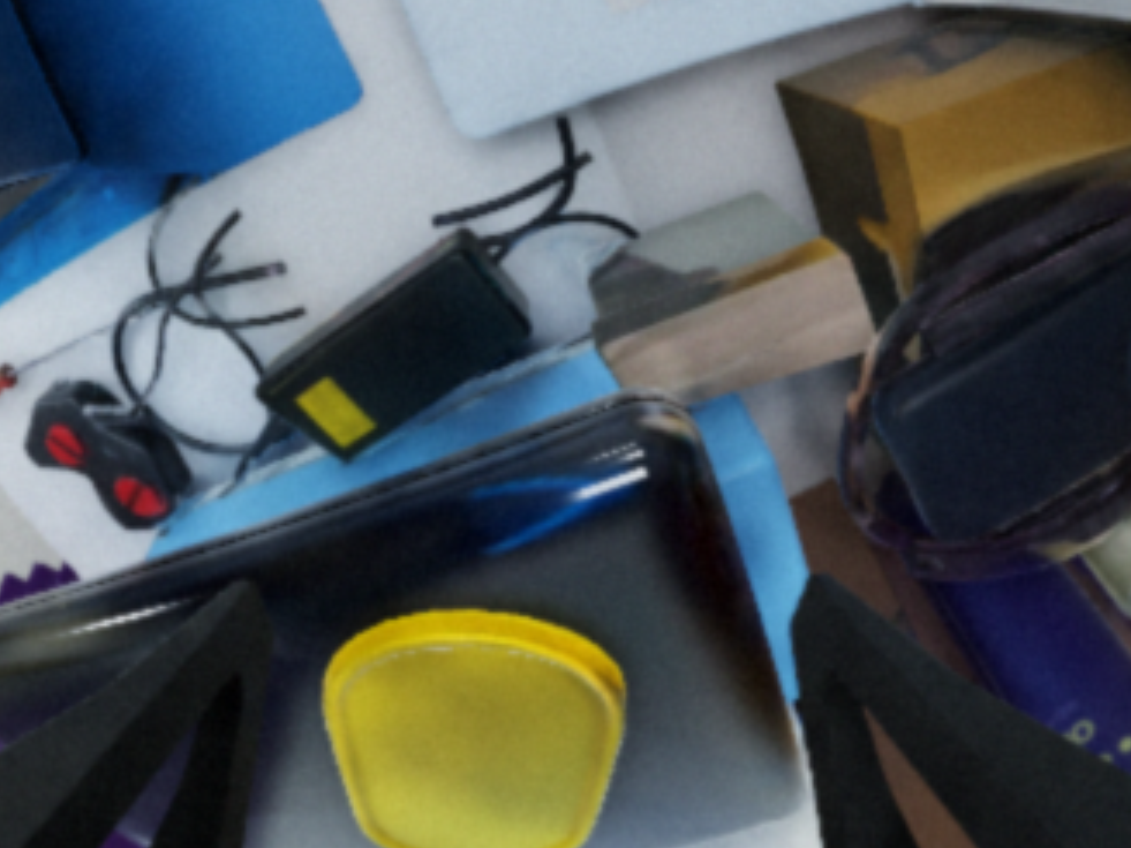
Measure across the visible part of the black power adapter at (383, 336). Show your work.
Physical size ~ 5.2 cm
Edges: (357, 297), (429, 404)
Apparent size = sqrt((429 - 357)**2 + (404 - 297)**2) = 129 px
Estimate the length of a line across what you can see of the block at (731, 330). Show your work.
Physical size ~ 3.8 cm
Edges: (714, 277), (751, 387)
Apparent size = sqrt((751 - 714)**2 + (387 - 277)**2) = 116 px
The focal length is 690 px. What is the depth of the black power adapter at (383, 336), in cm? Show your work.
Depth = focal length * physical size / apparent size = 690 * 5.2 / 129 = 27.8 cm
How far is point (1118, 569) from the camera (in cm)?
21.9
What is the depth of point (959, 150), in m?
0.168
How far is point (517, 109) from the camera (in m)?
0.242
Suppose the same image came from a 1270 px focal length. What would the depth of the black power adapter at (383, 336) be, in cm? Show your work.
Depth = focal length * physical size / apparent size = 1270 * 5.2 / 129 = 51.2 cm
